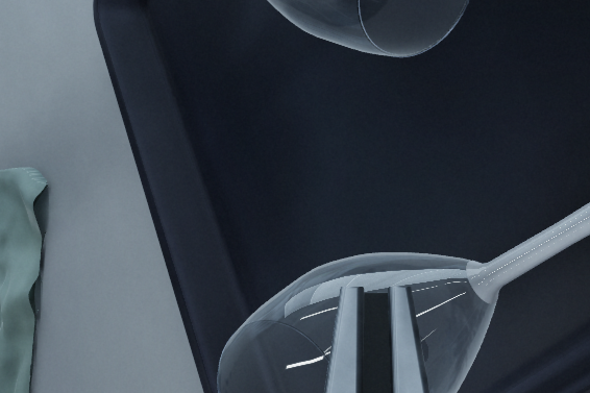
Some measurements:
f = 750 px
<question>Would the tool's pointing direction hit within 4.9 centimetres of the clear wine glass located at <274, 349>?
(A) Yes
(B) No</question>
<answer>(B) No</answer>
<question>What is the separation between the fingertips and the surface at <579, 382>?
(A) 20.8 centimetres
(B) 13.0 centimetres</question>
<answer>(B) 13.0 centimetres</answer>
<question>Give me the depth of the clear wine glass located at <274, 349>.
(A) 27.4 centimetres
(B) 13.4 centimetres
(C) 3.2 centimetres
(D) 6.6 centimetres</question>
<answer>(A) 27.4 centimetres</answer>
